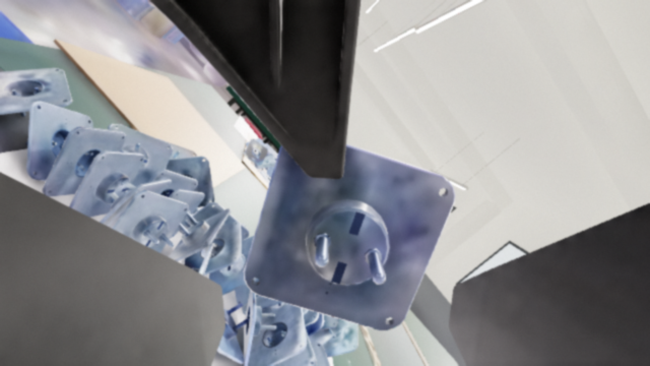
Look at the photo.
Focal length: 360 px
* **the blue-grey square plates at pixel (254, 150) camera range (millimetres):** 1093
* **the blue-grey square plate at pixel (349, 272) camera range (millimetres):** 125
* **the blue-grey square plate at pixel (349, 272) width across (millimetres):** 65
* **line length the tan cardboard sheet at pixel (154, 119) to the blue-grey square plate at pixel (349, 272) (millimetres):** 607
